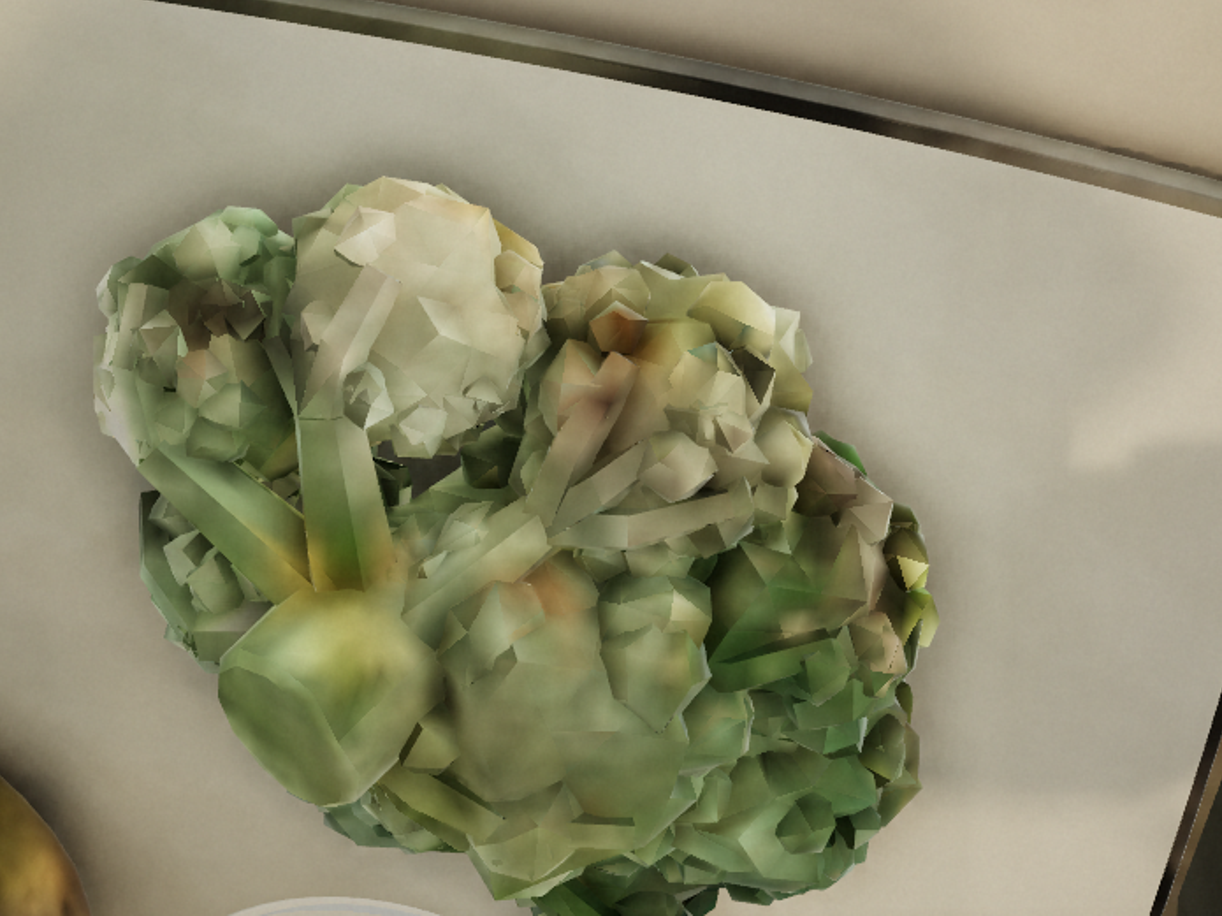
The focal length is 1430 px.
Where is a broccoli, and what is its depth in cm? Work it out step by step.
Position in the image: (607, 628)
Endpoints: (165, 619), (873, 483)
Apparent size = √((873 - 165)² + (619 - 483)²) = 721 px
Real size ≈ 4.9 cm
Depth = focal length · real size / apparent size = 1430 · 4.9 / 721 = 9.7 cm
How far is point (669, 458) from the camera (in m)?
0.086
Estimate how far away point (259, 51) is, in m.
0.109
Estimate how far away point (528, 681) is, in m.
0.088
